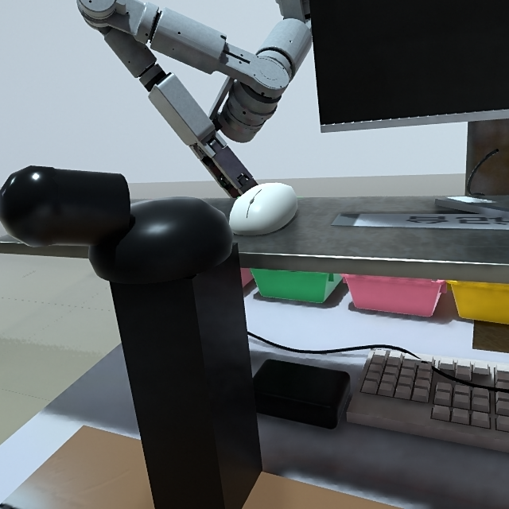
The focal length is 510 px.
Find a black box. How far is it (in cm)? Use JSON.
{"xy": [312, 391], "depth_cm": 59.5}
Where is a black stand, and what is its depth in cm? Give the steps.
Position in the image: (173, 238)
Opposite edges: (0, 190), (222, 262)
Apparent size = sqrt((222 - 0)^2 + (262 - 190)^2) = 233 px
Actual size: about 17.0 cm
Distance = focal length * actual size / apparent size = 510 * 17.0 / 233 = 37.2 cm
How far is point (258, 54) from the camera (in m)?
1.056
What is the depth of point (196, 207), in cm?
40.9
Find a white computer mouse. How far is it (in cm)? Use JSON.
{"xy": [248, 208], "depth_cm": 49.9}
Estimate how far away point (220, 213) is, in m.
0.427
